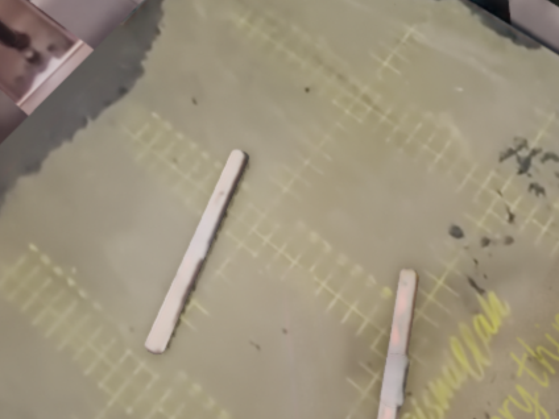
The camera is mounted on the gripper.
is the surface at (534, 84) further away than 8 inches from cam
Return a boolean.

true

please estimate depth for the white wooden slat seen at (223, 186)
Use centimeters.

Maybe 25.3 centimeters.

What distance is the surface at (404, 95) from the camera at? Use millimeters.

Maybe 259 millimeters.

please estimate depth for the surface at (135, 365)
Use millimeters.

I'd say 240 millimeters.

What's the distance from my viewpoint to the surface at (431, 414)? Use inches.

Depth: 8.8 inches.

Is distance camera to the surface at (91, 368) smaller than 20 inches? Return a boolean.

true

